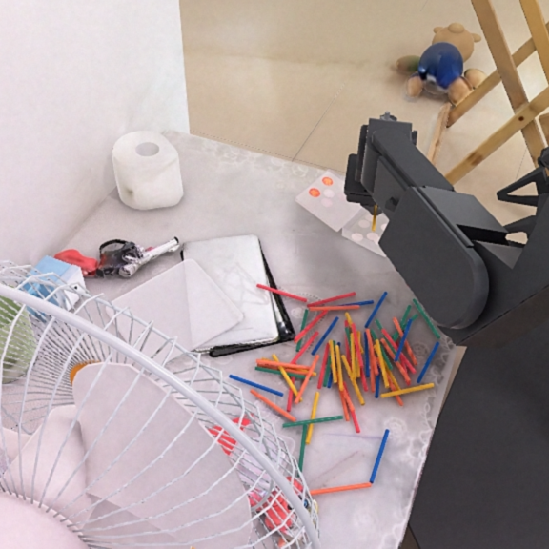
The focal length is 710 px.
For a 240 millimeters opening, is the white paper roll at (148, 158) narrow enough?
Yes.
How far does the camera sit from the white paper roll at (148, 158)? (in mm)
1094 millimeters.
